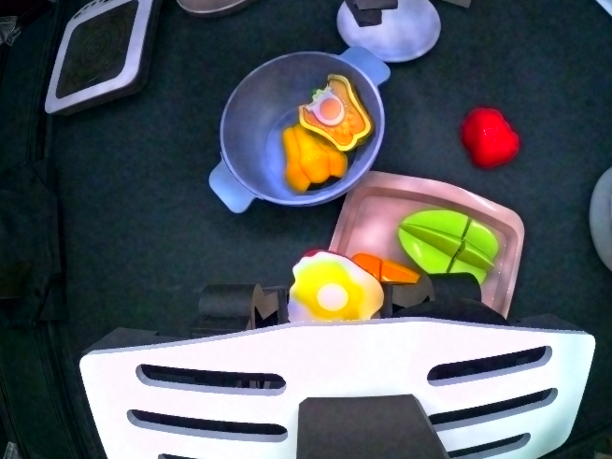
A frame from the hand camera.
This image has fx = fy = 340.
depth reading for the white toy induction cooker seen at (126, 36): 30.0 centimeters
depth reading for the green toy star fruit seen at (447, 227): 23.1 centimeters
depth reading for the surface at (370, 4): 10.3 centimeters
depth reading for the surface at (56, 335): 32.6 centimeters
depth reading for the surface at (79, 215): 32.9 centimeters
depth reading for the surface at (431, 194): 25.5 centimeters
